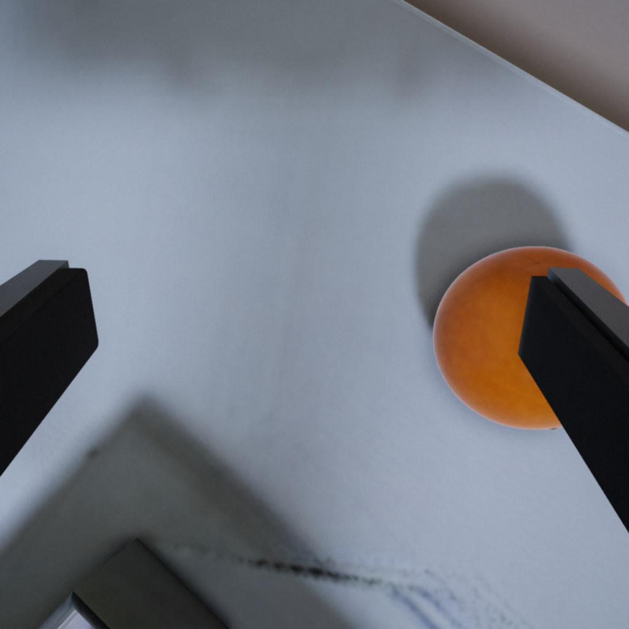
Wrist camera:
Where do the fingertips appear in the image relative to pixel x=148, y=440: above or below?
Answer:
above
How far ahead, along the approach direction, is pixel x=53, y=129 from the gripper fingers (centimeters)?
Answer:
10.6 centimeters
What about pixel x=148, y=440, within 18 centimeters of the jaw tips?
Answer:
yep
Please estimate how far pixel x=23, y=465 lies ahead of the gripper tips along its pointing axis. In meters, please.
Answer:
0.054 meters
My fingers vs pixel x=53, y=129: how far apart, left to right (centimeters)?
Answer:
left: 8.0 centimeters
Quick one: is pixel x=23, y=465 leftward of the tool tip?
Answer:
yep
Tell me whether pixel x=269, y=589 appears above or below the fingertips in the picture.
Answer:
below
